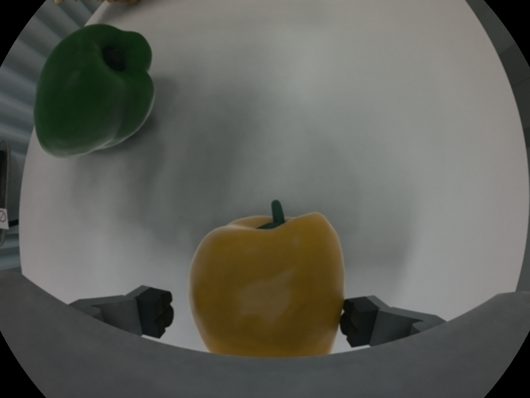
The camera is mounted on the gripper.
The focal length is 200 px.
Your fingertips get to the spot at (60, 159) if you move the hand 22 cm left, 10 cm up and 5 cm forward.
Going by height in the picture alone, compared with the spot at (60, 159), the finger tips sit lower.
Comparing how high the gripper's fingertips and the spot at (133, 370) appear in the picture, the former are higher.
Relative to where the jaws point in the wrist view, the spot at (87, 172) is 8 cm up.
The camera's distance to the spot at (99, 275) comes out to 13 cm.
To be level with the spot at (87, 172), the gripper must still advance 5 cm.
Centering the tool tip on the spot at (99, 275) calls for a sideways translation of 15 cm left.
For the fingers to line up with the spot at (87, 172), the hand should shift 16 cm left.
